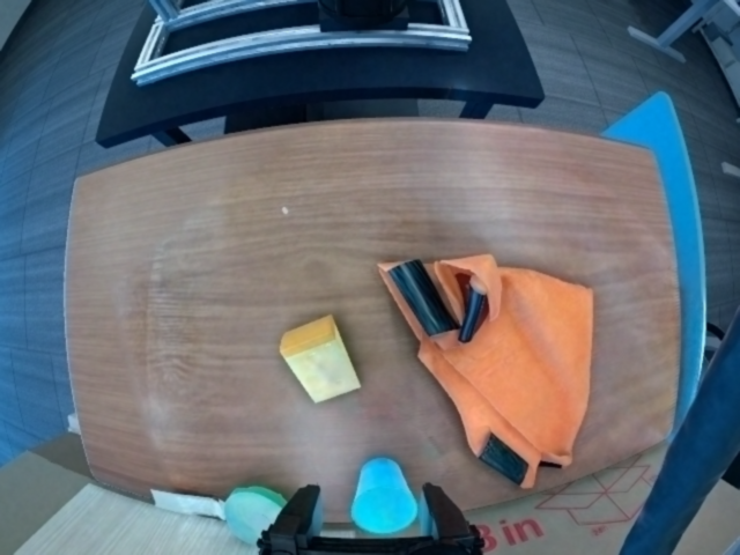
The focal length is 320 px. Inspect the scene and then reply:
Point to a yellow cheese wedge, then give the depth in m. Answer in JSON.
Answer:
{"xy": [322, 376], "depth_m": 0.214}

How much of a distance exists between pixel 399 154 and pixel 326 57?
148 mm

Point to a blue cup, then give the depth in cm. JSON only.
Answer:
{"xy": [374, 497], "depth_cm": 20.7}

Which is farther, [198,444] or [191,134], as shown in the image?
[191,134]

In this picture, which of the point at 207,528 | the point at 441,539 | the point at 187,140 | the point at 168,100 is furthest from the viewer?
the point at 187,140

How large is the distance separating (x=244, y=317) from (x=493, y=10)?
0.445 m

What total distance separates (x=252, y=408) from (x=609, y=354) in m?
0.315

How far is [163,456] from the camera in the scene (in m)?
0.220

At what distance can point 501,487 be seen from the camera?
0.224m

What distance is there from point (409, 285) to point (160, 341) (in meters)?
0.210

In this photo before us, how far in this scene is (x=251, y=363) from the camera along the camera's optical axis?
228mm

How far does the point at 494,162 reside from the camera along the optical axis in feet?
0.796

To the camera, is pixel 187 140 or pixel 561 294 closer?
pixel 561 294

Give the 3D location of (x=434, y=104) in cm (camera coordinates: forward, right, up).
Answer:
(105.4, 23.7, 63.8)

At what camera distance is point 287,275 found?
233 millimetres

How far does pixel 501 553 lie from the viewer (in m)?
0.169

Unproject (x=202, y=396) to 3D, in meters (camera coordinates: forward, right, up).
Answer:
(0.225, -0.136, -0.096)

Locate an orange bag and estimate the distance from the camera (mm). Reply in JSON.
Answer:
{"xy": [468, 326], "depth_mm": 201}

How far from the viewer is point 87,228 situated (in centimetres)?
23.3

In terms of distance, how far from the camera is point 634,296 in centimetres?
23.8
